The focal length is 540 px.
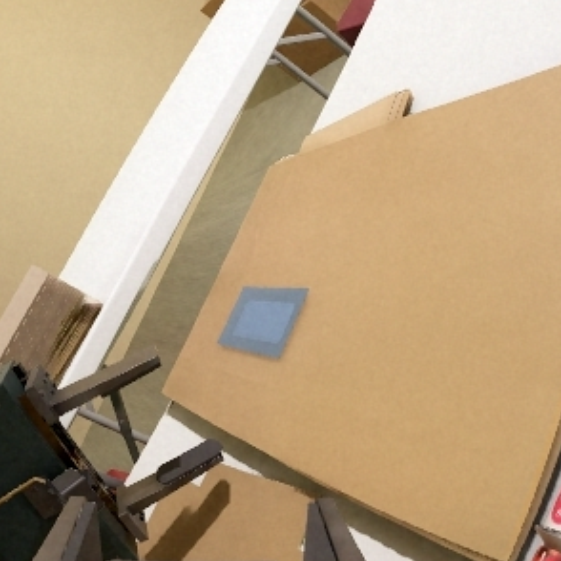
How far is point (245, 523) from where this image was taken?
1.045ft

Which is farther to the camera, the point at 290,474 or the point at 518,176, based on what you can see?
the point at 290,474

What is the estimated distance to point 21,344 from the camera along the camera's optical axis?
0.76m

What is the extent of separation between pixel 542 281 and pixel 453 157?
0.386ft

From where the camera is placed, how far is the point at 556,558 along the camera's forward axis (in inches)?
6.14

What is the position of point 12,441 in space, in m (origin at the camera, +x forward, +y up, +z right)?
(0.278, -0.099, -0.151)

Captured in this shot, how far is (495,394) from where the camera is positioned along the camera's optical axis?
0.714ft

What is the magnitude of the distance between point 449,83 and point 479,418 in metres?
0.26

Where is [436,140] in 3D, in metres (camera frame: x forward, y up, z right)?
(0.334, 0.088, 0.103)

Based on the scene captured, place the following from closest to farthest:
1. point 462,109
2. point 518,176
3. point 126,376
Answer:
point 518,176, point 126,376, point 462,109

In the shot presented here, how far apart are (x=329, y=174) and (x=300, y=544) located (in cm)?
27.9

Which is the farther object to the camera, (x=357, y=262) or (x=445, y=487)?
(x=357, y=262)

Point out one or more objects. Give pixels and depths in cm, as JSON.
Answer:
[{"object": "flat brown cardboard", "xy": [430, 334], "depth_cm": 26.5}, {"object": "blue rectangular sheet", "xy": [254, 332], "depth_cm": 39.9}]

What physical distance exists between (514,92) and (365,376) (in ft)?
0.61

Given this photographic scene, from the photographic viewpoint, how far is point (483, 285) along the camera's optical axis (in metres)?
0.25

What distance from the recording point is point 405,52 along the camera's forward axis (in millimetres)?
453

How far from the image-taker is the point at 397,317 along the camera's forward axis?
29.1 centimetres

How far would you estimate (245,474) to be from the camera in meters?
0.35
